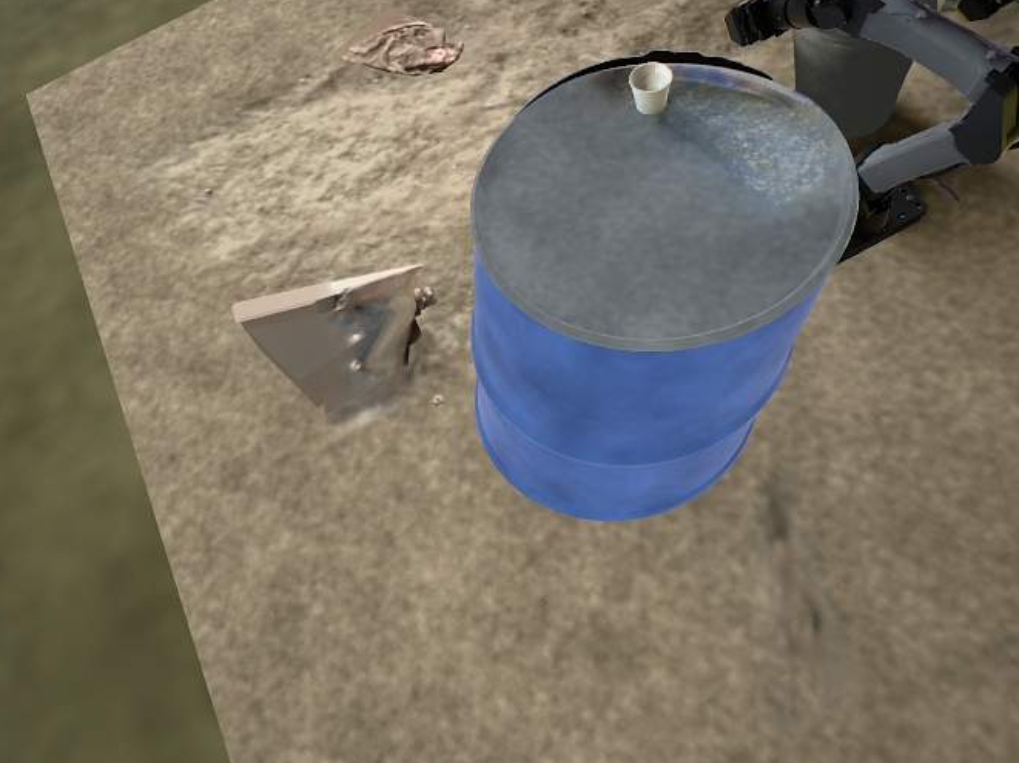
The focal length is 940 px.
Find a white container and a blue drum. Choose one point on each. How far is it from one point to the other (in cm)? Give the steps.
White container: pixel (649, 79), depth: about 119.2 cm
Blue drum: pixel (566, 453), depth: about 127.7 cm
Offset in the image plane: about 49.5 cm
Depth offset = 127.7 - 119.2 = 8.5 cm
Straight-line distance = sqrt(offset in the image plane^2 + depth offset^2) = sqrt(49.5^2 + 8.5^2) = 50.2 cm
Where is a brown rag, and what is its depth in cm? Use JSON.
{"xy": [420, 45], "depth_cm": 205.2}
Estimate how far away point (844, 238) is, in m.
1.021
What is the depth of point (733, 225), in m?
1.074
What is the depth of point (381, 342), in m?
1.629
